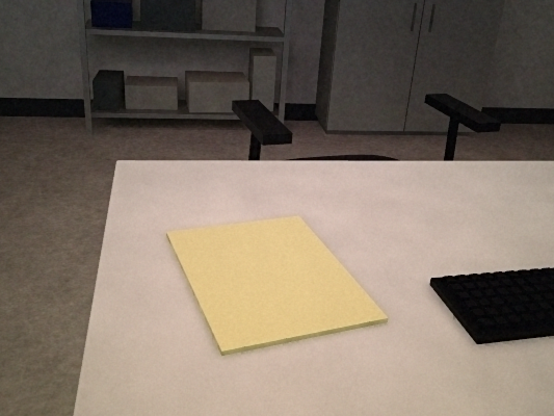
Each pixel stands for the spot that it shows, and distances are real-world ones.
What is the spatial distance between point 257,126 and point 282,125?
6.1cm

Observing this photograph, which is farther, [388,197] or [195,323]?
[388,197]

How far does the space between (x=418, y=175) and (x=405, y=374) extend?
1.909ft

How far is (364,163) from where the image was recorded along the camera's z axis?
1228 millimetres

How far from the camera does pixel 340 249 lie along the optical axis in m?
0.920

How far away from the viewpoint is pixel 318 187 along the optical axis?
1.112 meters

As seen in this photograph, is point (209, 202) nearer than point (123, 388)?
No

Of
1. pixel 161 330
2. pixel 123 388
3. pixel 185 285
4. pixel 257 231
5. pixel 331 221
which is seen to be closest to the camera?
pixel 123 388

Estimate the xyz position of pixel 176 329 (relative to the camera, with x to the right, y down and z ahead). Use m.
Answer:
(-0.116, 0.139, 0.730)

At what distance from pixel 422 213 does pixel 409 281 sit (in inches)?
8.70

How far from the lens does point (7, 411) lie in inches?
61.45

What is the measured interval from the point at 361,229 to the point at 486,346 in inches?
11.88

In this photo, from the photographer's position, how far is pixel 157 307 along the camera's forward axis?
766 mm

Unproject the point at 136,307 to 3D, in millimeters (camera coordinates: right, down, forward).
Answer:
(-168, 119, 763)

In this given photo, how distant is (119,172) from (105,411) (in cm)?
57.9

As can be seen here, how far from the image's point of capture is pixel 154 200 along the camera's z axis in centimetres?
102.6

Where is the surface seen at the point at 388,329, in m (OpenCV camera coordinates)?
(0.134, 0.145, 0.753)

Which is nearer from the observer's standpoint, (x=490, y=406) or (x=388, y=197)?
(x=490, y=406)

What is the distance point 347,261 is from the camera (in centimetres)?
89.0

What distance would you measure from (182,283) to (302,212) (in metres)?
0.276

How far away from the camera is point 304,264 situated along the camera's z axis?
0.861 metres

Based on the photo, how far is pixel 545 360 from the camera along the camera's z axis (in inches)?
28.24

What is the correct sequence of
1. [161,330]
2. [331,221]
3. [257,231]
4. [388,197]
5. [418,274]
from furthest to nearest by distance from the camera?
[388,197] → [331,221] → [257,231] → [418,274] → [161,330]
